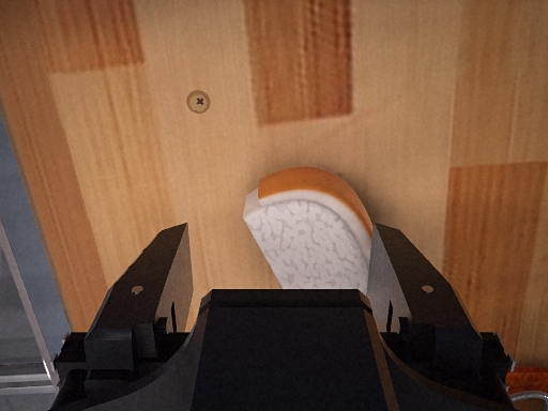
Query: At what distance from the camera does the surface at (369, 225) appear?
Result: 0.17 metres
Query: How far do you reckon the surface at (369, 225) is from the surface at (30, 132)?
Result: 0.12 metres
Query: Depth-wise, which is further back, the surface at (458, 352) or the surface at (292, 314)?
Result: the surface at (458, 352)
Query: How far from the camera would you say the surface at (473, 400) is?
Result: 0.10 metres
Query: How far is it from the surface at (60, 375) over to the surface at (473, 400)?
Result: 0.09 metres
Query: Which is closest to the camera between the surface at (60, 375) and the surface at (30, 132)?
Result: the surface at (60, 375)
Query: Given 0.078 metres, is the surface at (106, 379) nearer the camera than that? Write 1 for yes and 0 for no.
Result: 0
